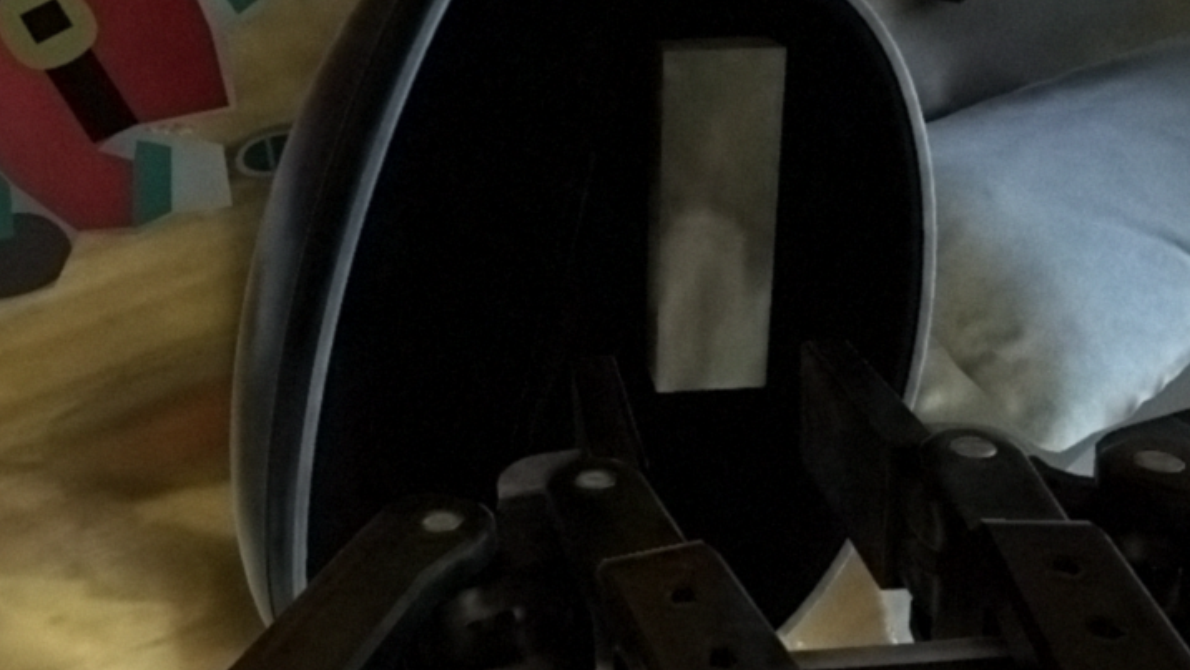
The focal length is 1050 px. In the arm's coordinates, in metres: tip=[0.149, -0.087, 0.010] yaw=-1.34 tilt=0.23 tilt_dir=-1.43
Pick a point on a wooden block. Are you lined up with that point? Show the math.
Wooden block: at (705, 344)
Where the gripper would land: (579, 282)
Offset right in the picture ≈ 0.024 m
Offset up in the picture ≈ -0.014 m
Picture right, in the arm's axes = (cos(yaw), sin(yaw)) = (cos(-1.34), sin(-1.34)) = (0.229, -0.973)
Picture up, in the arm's axes = (-sin(yaw), cos(yaw)) = (0.973, 0.229)
Move = offset right × picture right + offset up × picture up = 0.024 × (0.229, -0.973) + (-0.014) × (0.973, 0.229) = (-0.008, -0.027) m
Target = tip + move = (0.149, -0.087) + (-0.008, -0.027) = (0.141, -0.114) m
Distance to move = √((-0.008)² + (-0.027)²) = 0.028 m
Lined up (within 0.02 m)? 0.028 ≥ 0.02, so no
